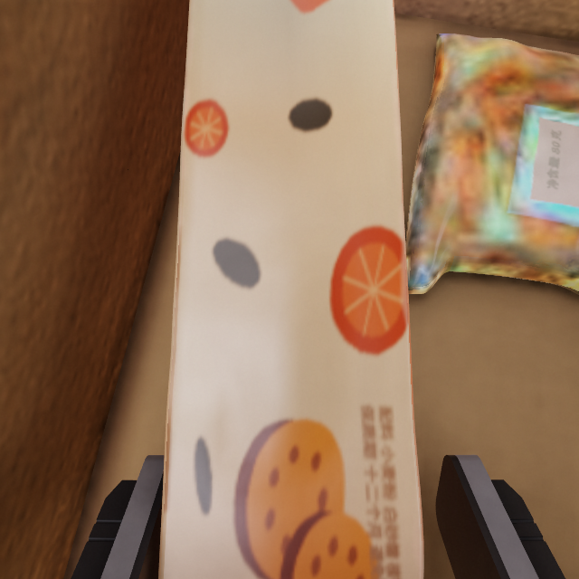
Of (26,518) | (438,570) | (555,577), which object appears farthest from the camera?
(438,570)

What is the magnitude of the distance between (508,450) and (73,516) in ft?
0.507

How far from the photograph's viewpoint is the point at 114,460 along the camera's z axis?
0.577 feet

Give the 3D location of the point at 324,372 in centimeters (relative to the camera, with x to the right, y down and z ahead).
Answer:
(0.7, 1.7, 10.0)

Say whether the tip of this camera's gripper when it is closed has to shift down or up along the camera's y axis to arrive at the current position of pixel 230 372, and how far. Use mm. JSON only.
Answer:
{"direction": "up", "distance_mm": 30}

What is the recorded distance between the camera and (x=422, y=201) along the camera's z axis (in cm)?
18.2

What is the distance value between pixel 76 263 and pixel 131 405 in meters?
0.065

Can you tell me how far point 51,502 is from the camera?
0.149 metres

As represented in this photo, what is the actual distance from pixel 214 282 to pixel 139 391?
96mm

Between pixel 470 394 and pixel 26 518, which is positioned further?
pixel 470 394

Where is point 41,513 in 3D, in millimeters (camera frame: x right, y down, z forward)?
(-74, 66, 144)

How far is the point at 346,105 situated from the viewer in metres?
0.115

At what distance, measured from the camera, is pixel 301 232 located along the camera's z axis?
0.108 metres

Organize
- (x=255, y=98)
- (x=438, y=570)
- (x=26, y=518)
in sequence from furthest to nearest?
(x=438, y=570) → (x=26, y=518) → (x=255, y=98)

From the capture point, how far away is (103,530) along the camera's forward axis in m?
0.097

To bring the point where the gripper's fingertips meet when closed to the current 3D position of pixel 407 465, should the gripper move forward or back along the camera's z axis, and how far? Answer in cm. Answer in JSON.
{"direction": "back", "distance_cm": 2.0}

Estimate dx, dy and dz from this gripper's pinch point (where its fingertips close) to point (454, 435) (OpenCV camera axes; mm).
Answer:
(55, 6, 61)

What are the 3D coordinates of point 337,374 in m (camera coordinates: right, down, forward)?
(0.010, 0.017, 0.101)

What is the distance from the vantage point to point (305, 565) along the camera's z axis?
0.300ft

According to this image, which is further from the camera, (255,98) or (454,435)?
(454,435)

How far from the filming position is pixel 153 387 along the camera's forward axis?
0.182 metres

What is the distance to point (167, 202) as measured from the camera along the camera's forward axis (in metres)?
0.201

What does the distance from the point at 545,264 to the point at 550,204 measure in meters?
0.021

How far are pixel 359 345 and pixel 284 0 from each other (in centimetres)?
8.8

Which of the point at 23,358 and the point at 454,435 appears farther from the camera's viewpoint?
the point at 454,435

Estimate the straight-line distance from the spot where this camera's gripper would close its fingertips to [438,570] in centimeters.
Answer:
8.4

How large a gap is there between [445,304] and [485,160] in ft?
0.182
